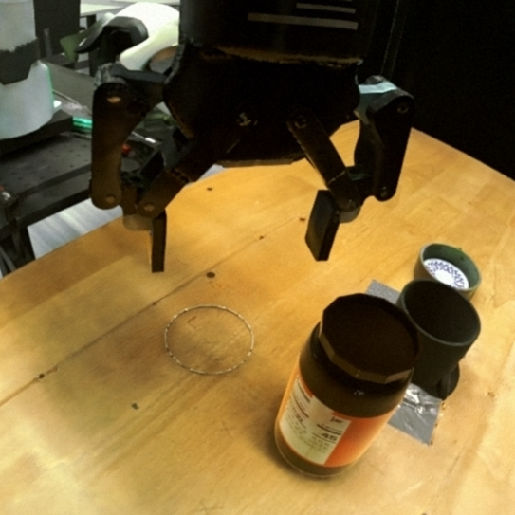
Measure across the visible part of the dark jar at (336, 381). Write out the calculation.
Physical size ≈ 6.6 cm
Endpoints: (297, 357), (392, 415)
Apparent size = √((392 - 297)² + (415 - 357)²) = 111 px
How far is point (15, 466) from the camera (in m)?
0.286
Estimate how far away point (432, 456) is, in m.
0.315
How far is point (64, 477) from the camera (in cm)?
28.5
